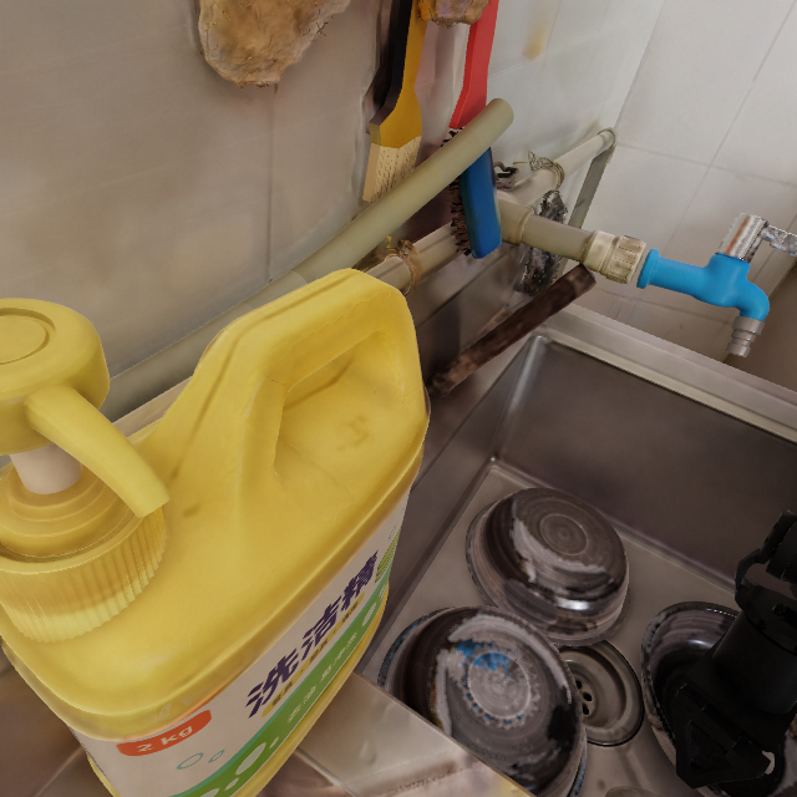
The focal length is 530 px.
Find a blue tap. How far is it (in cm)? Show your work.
Position in the image: (704, 282)
Opposite edges: (656, 249), (763, 326)
Size in pixels = √((763 - 656)² + (326 - 249)²) = 132 px
Actual size ≈ 9.5 cm
Distance from the camera = focal length · actual size / size in pixels = 530 · 9.5 / 132 = 38.1 cm
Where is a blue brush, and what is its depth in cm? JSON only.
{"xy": [475, 238], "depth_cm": 36.3}
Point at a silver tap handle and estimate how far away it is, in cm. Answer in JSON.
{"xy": [752, 231], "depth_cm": 37.4}
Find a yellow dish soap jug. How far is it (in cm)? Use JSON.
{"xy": [275, 543], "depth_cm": 14.6}
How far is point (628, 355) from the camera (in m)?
0.624
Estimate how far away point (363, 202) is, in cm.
34.8
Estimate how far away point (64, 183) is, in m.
0.175
